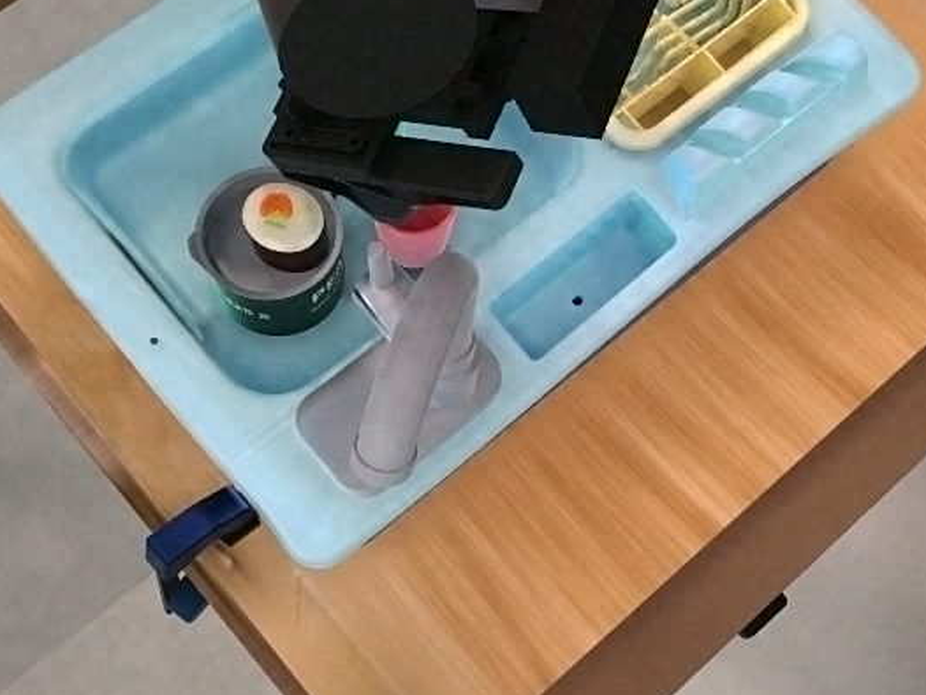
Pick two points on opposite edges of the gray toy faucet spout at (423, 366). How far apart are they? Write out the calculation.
True size ≈ 8.4 cm
Opposite edges: (372, 485), (469, 259)
Size in the image = √((469 − 372)² + (485 − 259)²) = 246 px
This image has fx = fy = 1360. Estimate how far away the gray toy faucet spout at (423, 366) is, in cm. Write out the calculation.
Distance from the camera = focal length × true size / size in the image = 1360 × 8.4 / 246 = 46.4 cm
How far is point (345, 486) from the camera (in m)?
0.58
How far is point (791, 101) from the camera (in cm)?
65.5
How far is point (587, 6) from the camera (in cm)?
42.7
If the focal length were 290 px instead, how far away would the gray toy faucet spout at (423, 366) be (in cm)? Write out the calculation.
Distance from the camera = focal length × true size / size in the image = 290 × 8.4 / 246 = 9.9 cm
